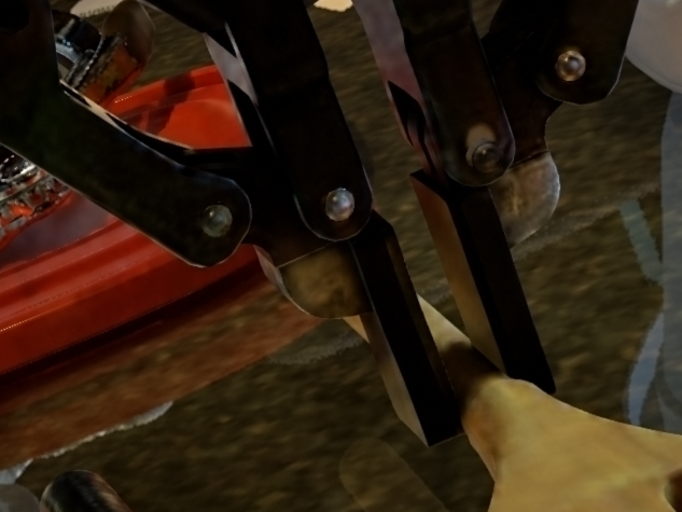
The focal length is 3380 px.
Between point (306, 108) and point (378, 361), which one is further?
point (378, 361)

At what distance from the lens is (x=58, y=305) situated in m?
0.743

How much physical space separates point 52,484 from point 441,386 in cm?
13.4

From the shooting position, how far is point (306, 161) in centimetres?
51.4

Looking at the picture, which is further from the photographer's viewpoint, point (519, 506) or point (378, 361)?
point (378, 361)

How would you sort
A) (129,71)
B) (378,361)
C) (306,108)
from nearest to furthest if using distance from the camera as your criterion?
(306,108) → (378,361) → (129,71)

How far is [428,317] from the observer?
0.569 metres

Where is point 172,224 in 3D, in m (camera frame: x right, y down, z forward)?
(-0.025, -0.005, 0.511)

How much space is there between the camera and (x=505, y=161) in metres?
0.522

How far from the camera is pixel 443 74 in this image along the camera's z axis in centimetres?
51.6

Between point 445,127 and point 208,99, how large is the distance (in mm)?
344

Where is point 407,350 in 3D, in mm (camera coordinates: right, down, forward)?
(10, 15, 528)

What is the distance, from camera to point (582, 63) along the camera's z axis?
20.53 inches

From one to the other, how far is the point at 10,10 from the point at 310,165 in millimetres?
51

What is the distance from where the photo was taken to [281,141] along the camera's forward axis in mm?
512

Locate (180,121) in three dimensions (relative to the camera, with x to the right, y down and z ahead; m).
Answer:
(-0.040, -0.034, 0.850)

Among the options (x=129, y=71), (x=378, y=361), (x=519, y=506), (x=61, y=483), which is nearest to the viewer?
(x=519, y=506)

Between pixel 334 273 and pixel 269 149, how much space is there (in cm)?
2.3

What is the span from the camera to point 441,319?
569 millimetres

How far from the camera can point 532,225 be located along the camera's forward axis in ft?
1.743

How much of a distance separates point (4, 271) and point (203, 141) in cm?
6.7

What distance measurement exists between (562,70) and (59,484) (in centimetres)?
16.3

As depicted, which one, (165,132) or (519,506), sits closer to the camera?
(519,506)
